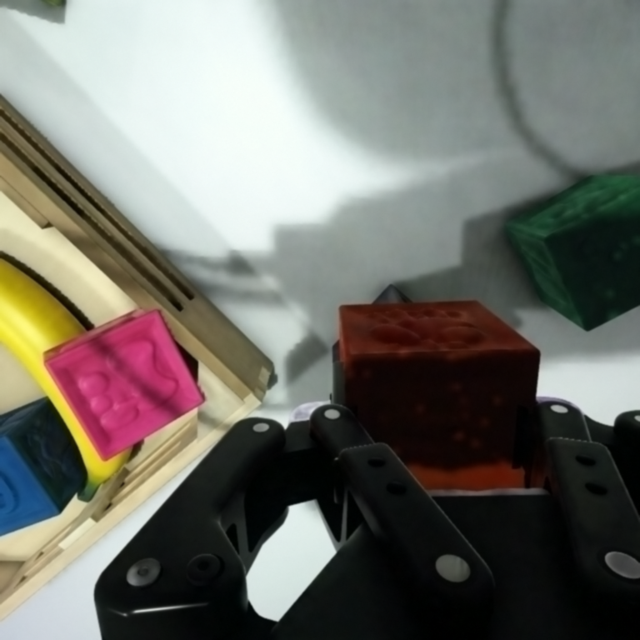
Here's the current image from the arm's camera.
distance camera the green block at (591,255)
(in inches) 8.5
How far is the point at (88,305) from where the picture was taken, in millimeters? 277
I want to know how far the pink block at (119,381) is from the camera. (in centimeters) 21.9
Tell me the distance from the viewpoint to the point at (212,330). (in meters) 0.253
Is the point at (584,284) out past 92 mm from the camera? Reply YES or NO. YES.
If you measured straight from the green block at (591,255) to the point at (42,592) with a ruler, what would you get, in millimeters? 435
